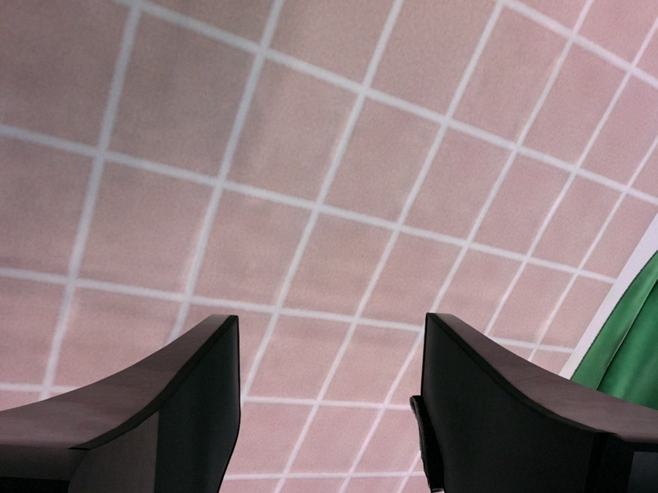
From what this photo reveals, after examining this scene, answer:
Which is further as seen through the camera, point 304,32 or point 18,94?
point 304,32

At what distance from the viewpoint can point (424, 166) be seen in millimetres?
221

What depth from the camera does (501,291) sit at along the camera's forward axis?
0.894ft

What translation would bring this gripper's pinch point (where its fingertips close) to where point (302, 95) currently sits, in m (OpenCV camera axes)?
(-0.011, -0.078, 0.073)

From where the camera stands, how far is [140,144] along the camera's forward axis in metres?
0.18

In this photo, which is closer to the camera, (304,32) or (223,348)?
(223,348)

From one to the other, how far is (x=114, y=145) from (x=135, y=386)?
0.403 feet

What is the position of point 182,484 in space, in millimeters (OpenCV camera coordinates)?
(-20, 33, 76)

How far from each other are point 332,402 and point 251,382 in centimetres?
4.7

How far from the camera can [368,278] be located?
0.781 ft

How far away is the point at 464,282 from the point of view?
0.26 meters

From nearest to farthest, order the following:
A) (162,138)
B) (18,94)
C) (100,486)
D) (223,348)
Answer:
1. (100,486)
2. (223,348)
3. (18,94)
4. (162,138)

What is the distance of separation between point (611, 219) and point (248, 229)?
7.40 inches

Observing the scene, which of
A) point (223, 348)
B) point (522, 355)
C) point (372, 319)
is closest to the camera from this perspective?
point (223, 348)

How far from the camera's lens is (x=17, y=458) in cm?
4.3

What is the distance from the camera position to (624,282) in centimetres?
30.8

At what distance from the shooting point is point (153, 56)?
16.7 centimetres

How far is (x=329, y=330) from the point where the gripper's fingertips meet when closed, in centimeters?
12.8

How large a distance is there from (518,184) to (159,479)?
21.5cm

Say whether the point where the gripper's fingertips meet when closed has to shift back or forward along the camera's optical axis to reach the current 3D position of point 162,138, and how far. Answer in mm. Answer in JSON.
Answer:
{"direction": "forward", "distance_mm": 63}

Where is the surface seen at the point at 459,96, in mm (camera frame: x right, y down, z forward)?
(51, -58, 213)

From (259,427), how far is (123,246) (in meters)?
0.11

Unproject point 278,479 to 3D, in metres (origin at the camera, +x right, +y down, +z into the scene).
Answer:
(-0.026, 0.118, 0.278)

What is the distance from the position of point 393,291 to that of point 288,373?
60 mm

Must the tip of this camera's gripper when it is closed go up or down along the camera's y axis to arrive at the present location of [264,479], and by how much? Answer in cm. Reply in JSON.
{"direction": "down", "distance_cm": 9.1}

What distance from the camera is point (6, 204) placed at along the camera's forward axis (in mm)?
172

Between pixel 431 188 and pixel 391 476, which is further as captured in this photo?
pixel 391 476
